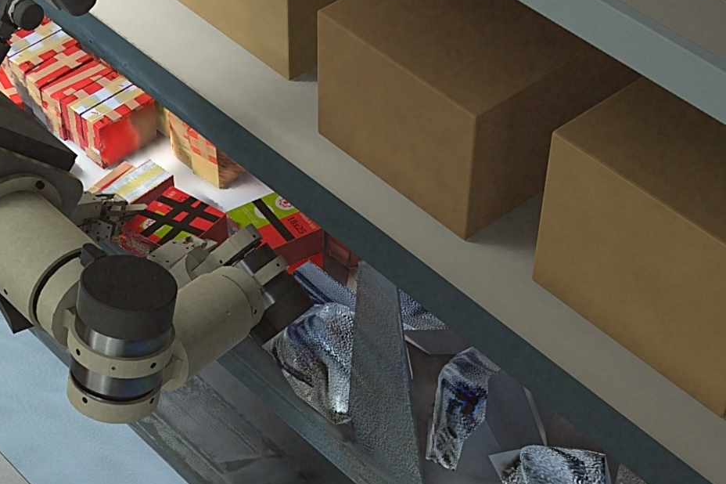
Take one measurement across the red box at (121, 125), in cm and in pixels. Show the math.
Actual size ≈ 14.5 cm
Opposite edges: (85, 146), (154, 106)
Size in the image = √((154 − 85)² + (146 − 106)²) = 80 px
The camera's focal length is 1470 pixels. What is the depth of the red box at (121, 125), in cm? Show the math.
Depth = focal length × actual size / size in the image = 1470 × 14.5 / 80 = 266.4 cm
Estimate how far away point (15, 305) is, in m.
1.72
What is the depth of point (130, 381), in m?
1.64
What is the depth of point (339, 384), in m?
2.22
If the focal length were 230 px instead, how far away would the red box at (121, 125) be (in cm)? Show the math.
Depth = focal length × actual size / size in the image = 230 × 14.5 / 80 = 41.7 cm
